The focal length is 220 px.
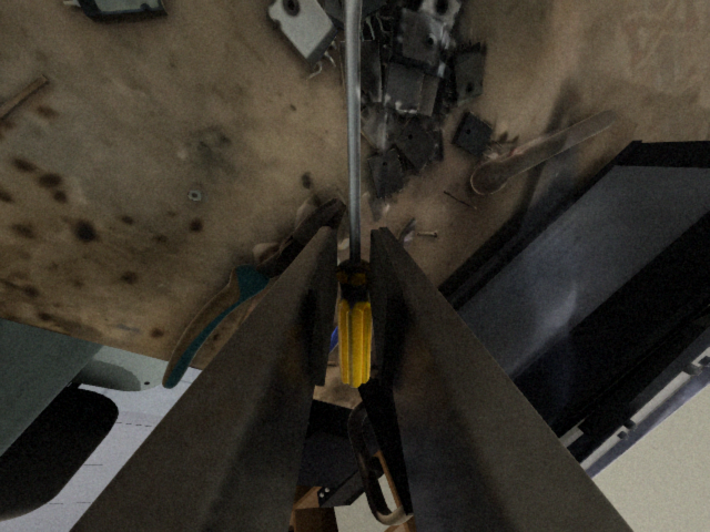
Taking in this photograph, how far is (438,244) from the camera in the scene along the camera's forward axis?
0.628 ft

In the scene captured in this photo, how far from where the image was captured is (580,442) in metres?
0.367

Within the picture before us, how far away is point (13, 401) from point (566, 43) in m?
0.668

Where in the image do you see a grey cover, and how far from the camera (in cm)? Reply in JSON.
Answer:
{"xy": [605, 429], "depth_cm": 10.2}

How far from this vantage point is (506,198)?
0.195m

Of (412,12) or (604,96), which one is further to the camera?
(604,96)

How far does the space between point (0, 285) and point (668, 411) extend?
0.344 m

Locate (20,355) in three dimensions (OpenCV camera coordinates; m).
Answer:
(-0.446, 0.119, 0.290)

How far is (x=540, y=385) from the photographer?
0.472ft

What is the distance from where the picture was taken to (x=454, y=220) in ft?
0.608

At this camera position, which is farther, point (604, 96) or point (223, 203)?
point (604, 96)

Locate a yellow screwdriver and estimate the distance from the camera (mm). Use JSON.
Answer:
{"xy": [351, 330], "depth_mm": 98}

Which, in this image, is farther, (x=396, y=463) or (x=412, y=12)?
(x=396, y=463)

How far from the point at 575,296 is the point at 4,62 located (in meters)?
0.320

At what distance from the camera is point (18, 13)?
0.256 feet

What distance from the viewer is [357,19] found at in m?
0.064

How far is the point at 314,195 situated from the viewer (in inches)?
5.46

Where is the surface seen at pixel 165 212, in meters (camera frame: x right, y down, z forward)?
(-0.102, -0.029, 0.117)

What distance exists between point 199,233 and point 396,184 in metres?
0.126

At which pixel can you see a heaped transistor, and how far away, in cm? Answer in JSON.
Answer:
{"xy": [466, 78], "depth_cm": 13.4}
